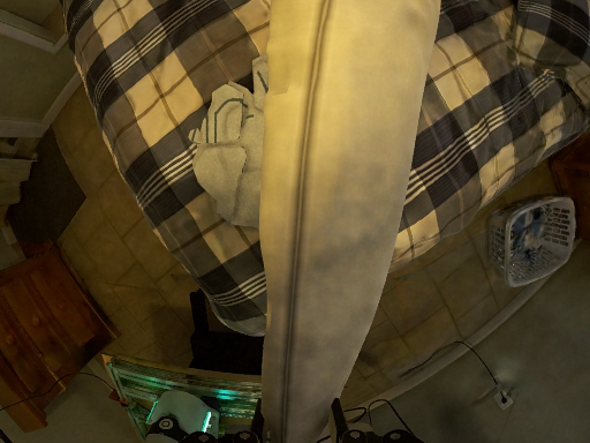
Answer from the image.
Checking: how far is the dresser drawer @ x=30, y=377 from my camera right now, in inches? The distance between the lens and the dresser drawer @ x=30, y=377 is 27.2in.
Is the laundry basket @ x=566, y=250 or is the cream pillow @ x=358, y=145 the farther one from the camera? Between the laundry basket @ x=566, y=250 and the cream pillow @ x=358, y=145, the greater distance from the camera belongs to the laundry basket.
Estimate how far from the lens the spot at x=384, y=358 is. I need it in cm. The depth of the spot at x=384, y=358 is 140.2cm.
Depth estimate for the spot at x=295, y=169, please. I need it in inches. The distance between the lens and the spot at x=295, y=169 is 3.4in.
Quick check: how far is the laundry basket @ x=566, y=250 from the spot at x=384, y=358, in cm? From the laundry basket @ x=566, y=250 to the spot at x=384, y=358 it is 127.9cm.
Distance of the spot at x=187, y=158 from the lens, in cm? The spot at x=187, y=158 appears at a camera distance of 53.3cm.
